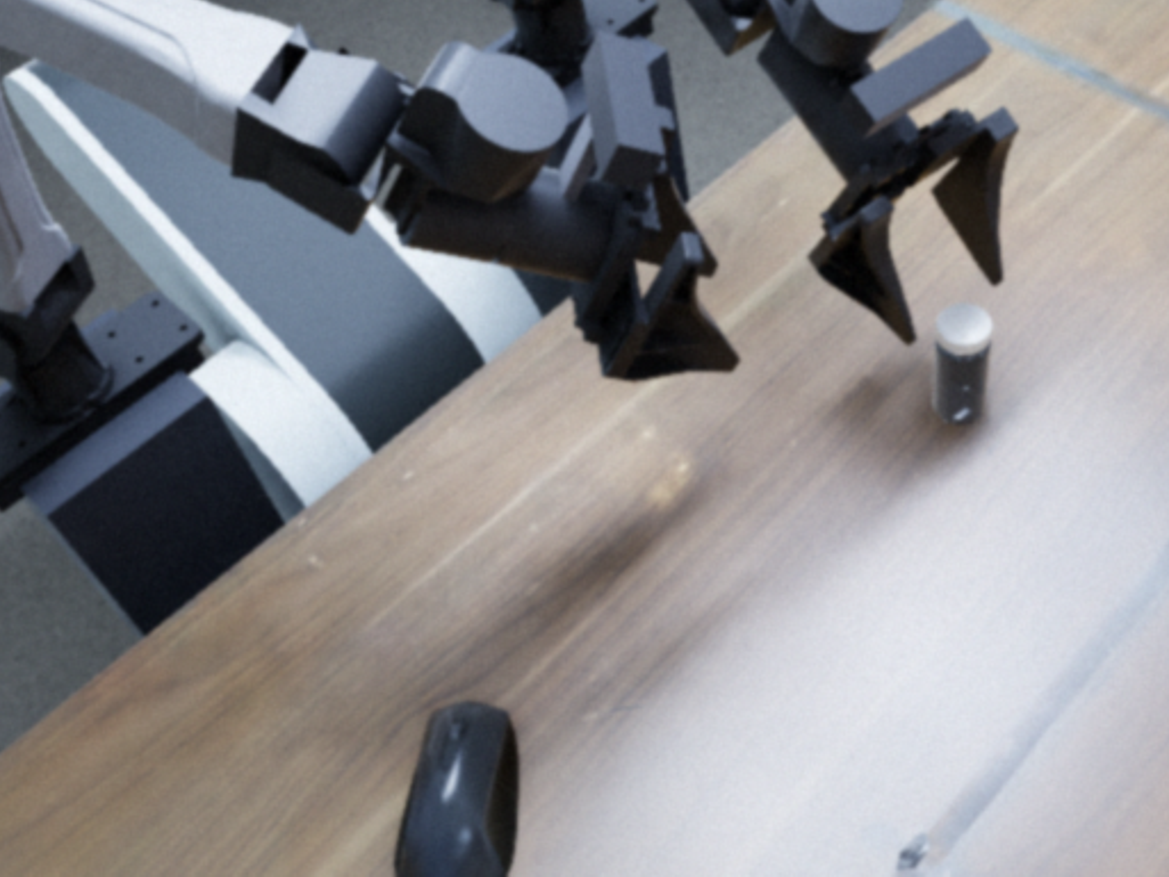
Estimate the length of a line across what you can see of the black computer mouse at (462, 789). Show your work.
Actual size ~ 6.4 cm
Endpoints: (410, 786), (519, 793)
Size in pixels = sqrt((519 - 410)**2 + (793 - 786)**2) = 109 px
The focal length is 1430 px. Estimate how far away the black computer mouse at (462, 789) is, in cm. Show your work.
Distance from the camera = focal length * actual size / size in pixels = 1430 * 6.4 / 109 = 84.0 cm
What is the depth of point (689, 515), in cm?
95.8
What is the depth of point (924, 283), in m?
1.07
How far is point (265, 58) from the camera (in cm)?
71.8
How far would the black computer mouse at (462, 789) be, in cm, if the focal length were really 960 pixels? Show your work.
Distance from the camera = focal length * actual size / size in pixels = 960 * 6.4 / 109 = 56.4 cm
